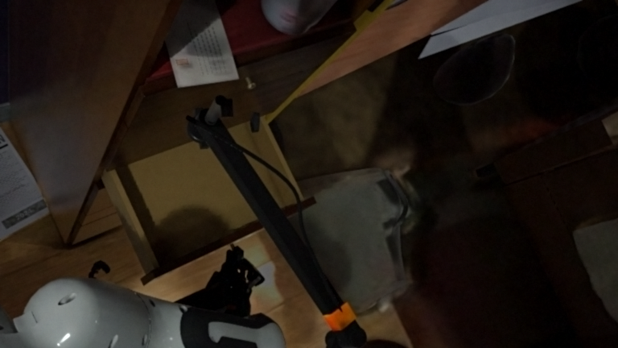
The range from the camera to pixel (501, 35) is 7.4ft.
The depth of pixel (299, 170) minus the depth of pixel (239, 38) comes out to 4.1ft.
Of pixel (582, 188) and pixel (485, 254), the one nearer the lens is pixel (582, 188).
The direct distance between pixel (485, 254) and pixel (239, 38) works out to 5.7ft.
A string stretched from pixel (401, 219) to pixel (582, 188) would measure 1.9ft.
Pixel (501, 35) and pixel (299, 170) sit about 2.9ft from each other.
The picture puts pixel (511, 342) at a depth of 7.4ft.
